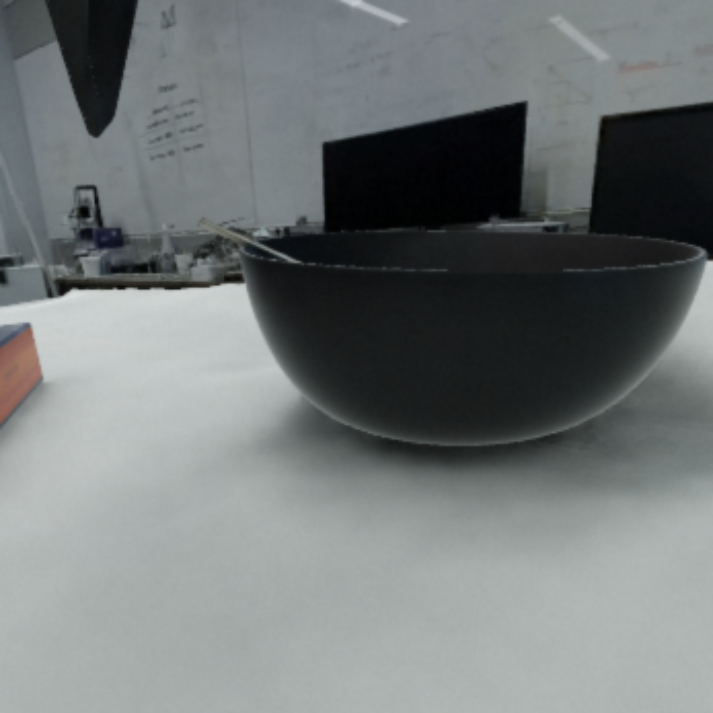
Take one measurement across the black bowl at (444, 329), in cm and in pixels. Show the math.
Physical size ≈ 13.1 cm
Edges: (263, 338), (676, 338)
Size in pixels = 676 − 263 = 413 px
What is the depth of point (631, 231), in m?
1.449
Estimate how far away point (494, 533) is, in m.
0.150
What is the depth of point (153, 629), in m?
0.125
